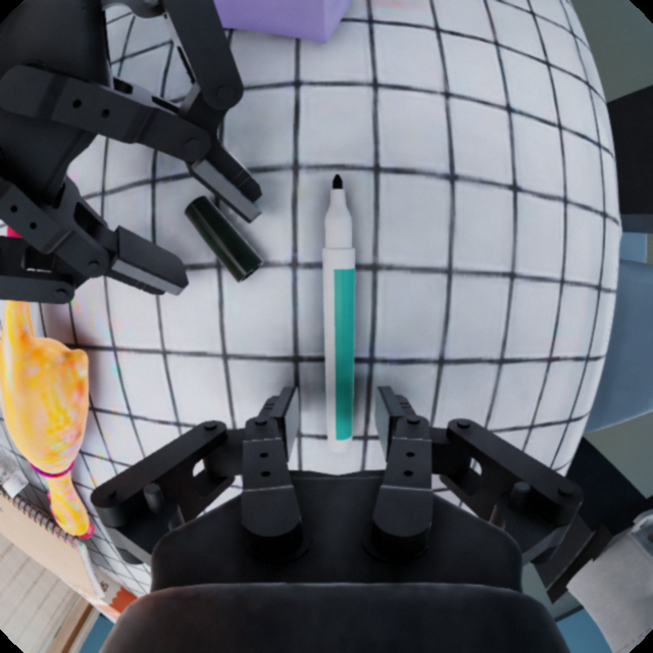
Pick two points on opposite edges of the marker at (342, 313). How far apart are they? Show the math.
True size ≈ 1.4 cm
Opposite edges: (324, 313), (354, 313)
Size in pixels = 354 - 324 = 30 px
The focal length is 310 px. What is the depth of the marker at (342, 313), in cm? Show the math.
Distance = focal length · true size / size in pixels = 310 · 1.4 / 30 = 14.5 cm
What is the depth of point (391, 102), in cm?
12.0
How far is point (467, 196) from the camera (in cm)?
13.1
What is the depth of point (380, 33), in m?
0.108
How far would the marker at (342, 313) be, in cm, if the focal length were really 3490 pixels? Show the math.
Distance = focal length · true size / size in pixels = 3490 · 1.4 / 30 = 162.9 cm
